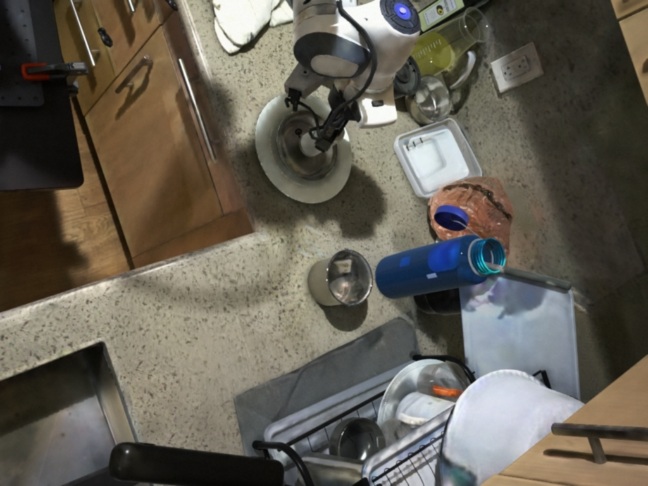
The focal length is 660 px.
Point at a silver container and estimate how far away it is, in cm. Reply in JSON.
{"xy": [343, 271], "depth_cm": 129.9}
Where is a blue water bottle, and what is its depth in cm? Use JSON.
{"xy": [411, 268], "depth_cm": 125.2}
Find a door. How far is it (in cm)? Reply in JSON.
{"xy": [152, 169], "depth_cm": 157.5}
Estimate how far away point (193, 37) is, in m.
1.210
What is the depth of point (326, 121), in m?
1.148
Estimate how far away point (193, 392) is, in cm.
109.3
